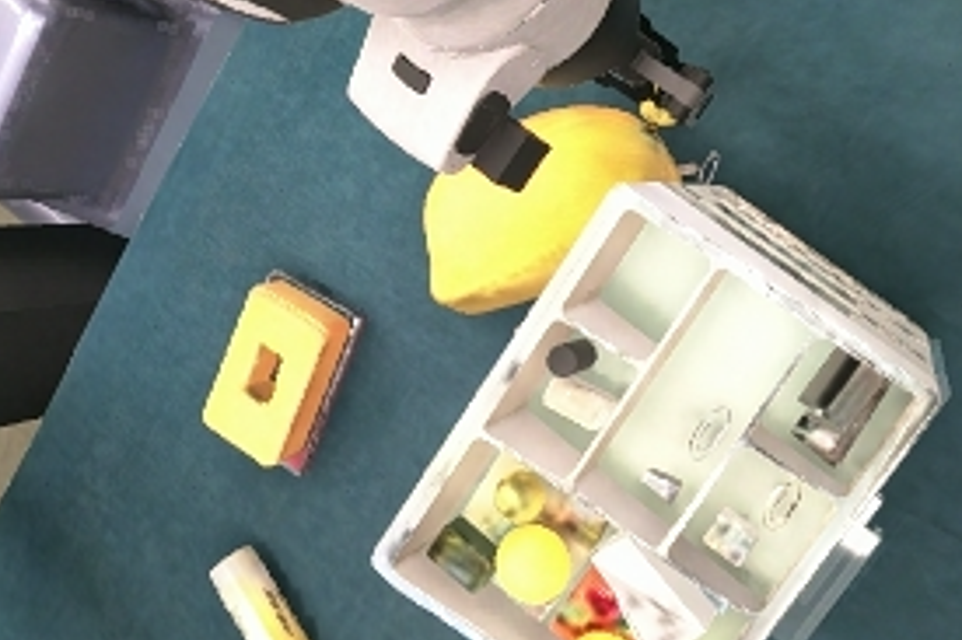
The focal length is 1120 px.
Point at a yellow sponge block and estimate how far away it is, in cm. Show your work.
Pixel: (243, 379)
Edge pixels: (245, 451), (308, 294)
Size in the image = √((308 - 245)² + (451 - 294)²) = 169 px
Actual size ≈ 11.9 cm
Depth = focal length × actual size / size in the image = 1120 × 11.9 / 169 = 78.9 cm
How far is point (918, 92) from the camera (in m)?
0.644
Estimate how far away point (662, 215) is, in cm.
46.4
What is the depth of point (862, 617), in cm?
65.2
